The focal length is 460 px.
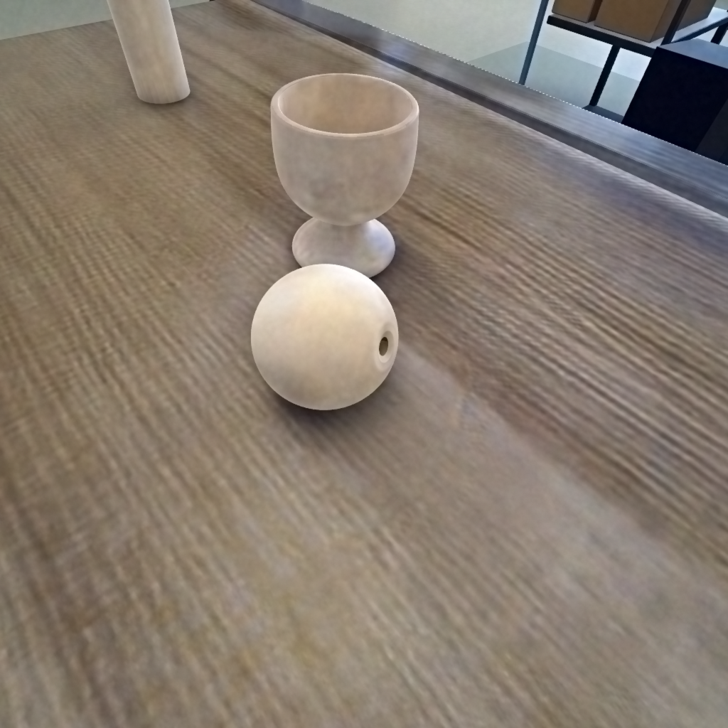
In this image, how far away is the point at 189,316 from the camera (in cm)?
16.5

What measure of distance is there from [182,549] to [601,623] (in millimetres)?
103

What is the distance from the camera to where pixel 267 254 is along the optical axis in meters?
0.188

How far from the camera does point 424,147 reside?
0.249 meters

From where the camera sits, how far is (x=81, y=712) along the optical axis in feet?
0.313

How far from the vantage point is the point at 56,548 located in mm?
115

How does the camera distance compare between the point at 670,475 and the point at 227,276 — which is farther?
the point at 227,276

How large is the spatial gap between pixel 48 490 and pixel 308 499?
70 mm

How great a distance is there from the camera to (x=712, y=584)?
116 millimetres

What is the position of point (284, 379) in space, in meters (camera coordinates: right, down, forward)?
(-0.021, 0.004, 0.119)

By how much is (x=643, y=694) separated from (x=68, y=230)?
24.3 centimetres

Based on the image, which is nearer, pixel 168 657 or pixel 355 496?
pixel 168 657

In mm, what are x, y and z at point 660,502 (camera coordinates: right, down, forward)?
(83, 39, 129)

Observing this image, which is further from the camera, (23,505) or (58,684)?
(23,505)

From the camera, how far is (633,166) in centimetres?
23.9

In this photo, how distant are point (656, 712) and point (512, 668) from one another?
1.21 inches

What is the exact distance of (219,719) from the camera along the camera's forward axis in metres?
0.096

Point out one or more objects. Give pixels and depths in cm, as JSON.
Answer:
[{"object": "light wooden ball", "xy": [353, 332], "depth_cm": 11.4}, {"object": "light wooden cylinder", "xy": [148, 50], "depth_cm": 24.6}, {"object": "light wooden egg cup", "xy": [351, 148], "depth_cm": 13.4}]
